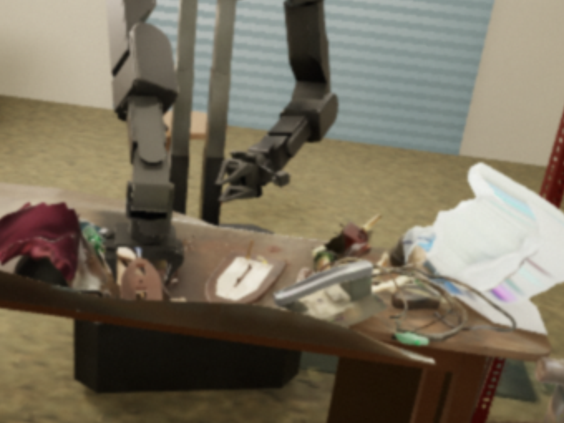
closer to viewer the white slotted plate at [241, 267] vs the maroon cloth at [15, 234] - The maroon cloth.
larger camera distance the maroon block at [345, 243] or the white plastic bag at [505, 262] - The maroon block.
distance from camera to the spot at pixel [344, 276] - 1.16 metres.
